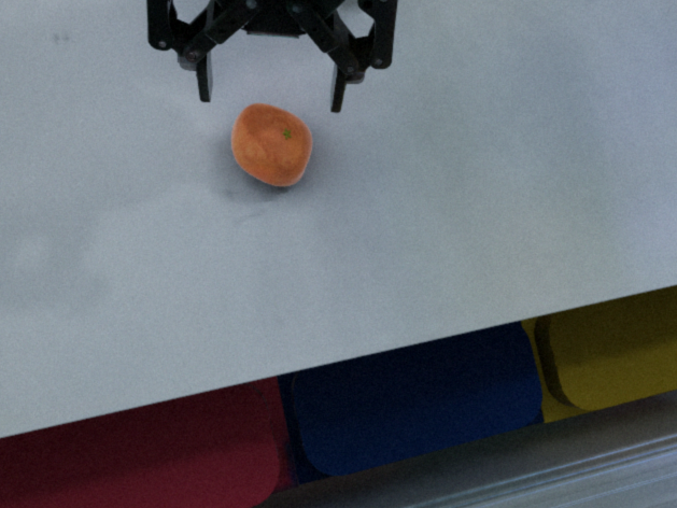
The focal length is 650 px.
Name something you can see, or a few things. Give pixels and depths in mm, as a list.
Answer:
- orange fruit (280, 137): 471 mm

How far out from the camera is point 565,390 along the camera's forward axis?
2.441ft

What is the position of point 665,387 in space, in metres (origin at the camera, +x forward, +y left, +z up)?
(0.758, -0.386, -0.158)

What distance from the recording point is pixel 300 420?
0.706 m

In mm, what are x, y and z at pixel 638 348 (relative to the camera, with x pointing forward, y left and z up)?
(761, -355, -111)

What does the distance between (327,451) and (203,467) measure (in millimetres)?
131

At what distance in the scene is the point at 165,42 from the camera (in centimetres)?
40.4

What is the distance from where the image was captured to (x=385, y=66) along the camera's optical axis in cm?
42.0

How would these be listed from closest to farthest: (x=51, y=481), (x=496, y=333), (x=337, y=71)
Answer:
(x=337, y=71)
(x=51, y=481)
(x=496, y=333)

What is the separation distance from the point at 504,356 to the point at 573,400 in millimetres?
96

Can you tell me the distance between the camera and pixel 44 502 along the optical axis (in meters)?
0.668

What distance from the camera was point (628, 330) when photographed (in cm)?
76.2

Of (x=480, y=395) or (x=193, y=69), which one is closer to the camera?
(x=193, y=69)

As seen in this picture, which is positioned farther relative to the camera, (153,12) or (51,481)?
(51,481)

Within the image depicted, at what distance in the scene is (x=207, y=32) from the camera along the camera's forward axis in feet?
1.294

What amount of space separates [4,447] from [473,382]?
495mm

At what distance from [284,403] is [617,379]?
388mm

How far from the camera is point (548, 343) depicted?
0.755 metres
